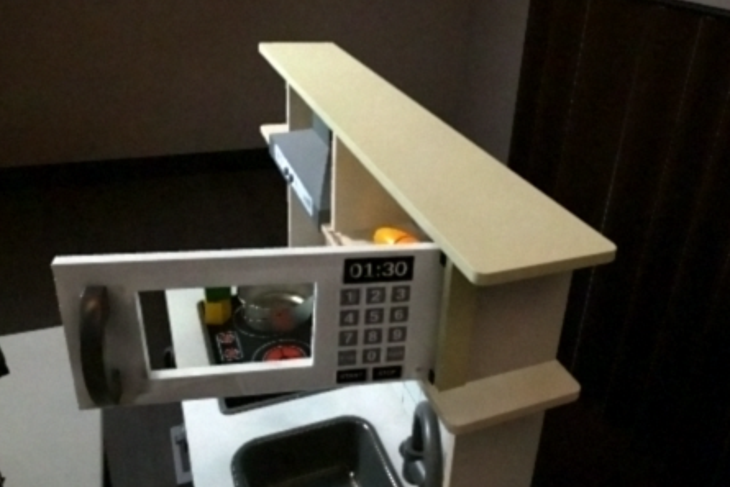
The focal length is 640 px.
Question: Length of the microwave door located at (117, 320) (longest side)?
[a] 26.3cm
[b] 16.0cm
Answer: [a] 26.3cm

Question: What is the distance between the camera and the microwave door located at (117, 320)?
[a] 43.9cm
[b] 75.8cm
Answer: [a] 43.9cm

